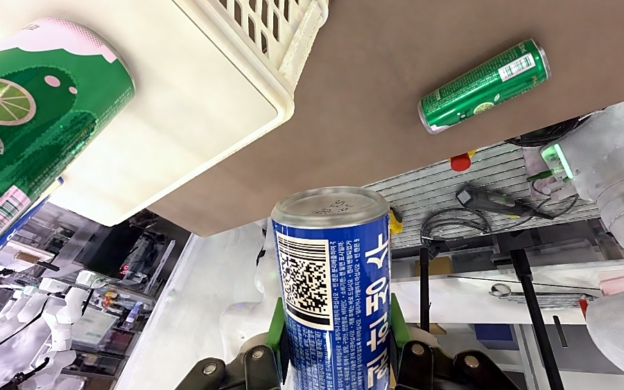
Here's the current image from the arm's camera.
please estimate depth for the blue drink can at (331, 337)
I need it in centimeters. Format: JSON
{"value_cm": 10.4}
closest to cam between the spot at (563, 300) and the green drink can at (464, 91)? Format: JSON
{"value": "green drink can at (464, 91)"}
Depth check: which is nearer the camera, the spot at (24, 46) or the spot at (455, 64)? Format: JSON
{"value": "spot at (24, 46)"}
